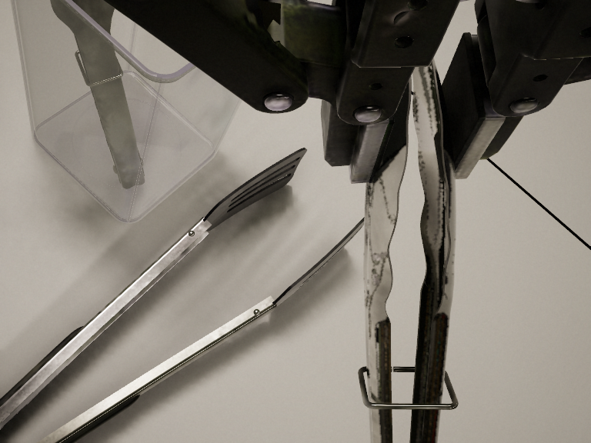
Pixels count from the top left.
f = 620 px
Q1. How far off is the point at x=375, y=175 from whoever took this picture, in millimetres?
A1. about 158 mm

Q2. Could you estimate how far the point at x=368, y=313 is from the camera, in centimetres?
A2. about 17.9 cm

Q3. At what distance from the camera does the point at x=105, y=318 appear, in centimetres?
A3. about 35.3 cm

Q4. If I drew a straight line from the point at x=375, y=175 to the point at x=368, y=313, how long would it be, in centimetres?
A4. about 4.4 cm

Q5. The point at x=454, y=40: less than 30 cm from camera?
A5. no

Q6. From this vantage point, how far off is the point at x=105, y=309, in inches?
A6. about 14.0 in

